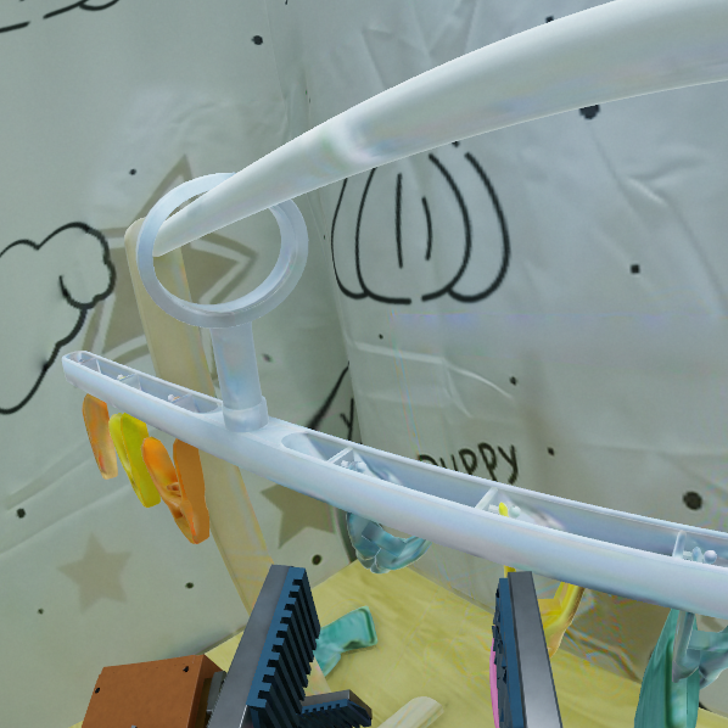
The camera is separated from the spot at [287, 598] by 112 millimetres.
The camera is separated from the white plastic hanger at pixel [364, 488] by 161 millimetres.
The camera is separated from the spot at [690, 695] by 122 millimetres.
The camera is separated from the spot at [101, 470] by 307 millimetres.
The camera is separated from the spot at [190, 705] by 216 millimetres.
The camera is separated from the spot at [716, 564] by 113 millimetres.
